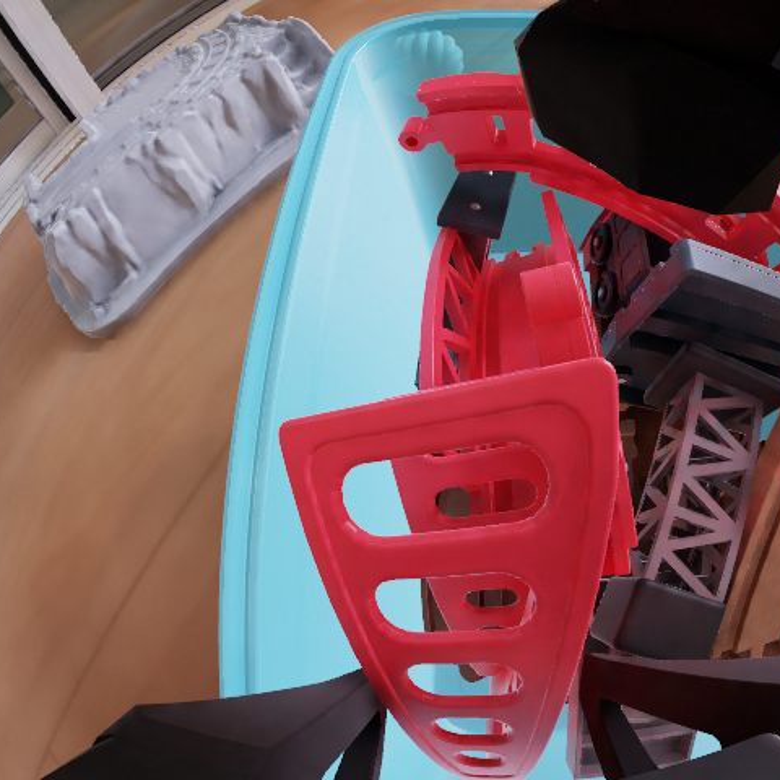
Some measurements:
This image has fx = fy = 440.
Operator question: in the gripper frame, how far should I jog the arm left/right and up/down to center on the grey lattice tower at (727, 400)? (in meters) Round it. Right 0.08 meters, then up 0.07 meters
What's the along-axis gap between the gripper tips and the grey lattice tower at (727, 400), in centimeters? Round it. 2 centimeters
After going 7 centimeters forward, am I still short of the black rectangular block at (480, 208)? No
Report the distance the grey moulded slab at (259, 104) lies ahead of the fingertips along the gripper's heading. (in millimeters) 138 millimeters
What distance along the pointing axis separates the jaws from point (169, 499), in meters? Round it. 0.12 meters
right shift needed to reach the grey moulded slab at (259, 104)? No
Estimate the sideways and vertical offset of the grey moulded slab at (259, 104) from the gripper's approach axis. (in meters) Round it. Left 0.14 meters, then up 0.30 meters
